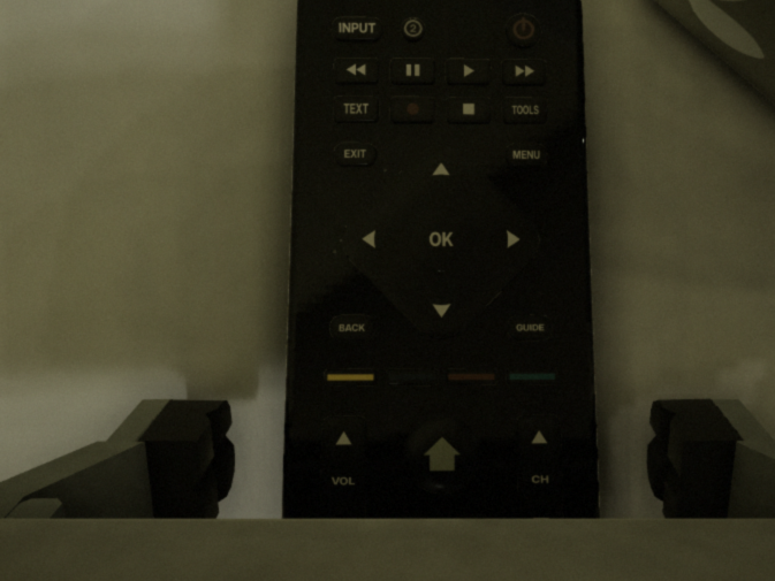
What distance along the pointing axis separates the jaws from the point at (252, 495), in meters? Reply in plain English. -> Moving straight along its axis, the tool tip reaches the level of the point at (252, 495) after 0.009 m.
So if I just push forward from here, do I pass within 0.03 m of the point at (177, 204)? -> No.
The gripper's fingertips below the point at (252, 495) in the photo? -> No.
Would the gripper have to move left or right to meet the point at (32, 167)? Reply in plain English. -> The lateral correction needed for the point at (32, 167) is to the left.
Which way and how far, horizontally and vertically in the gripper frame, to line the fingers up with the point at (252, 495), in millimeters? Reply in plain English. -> Aligning the claw with the point at (252, 495) in the tool frame takes 39 mm left and 20 mm down.
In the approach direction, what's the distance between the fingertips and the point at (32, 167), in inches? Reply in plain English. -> The forward distance from the fingertips along the gripper's pointing direction to the point at (32, 167) is 1.5 in.
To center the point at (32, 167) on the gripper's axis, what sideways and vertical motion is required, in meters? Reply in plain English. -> To line the gripper up with the point at (32, 167) in its own frame, it should move 0.090 m left and 0.043 m up.
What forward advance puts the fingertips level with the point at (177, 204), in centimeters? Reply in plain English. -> Depth-wise, along the approach, the point at (177, 204) lies in front of the fingers by 3.5 cm.
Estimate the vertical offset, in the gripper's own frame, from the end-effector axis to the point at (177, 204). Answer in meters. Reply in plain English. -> The up/down offset of the point at (177, 204) from the tool axis, in the gripper's frame, is 0.036 m up.
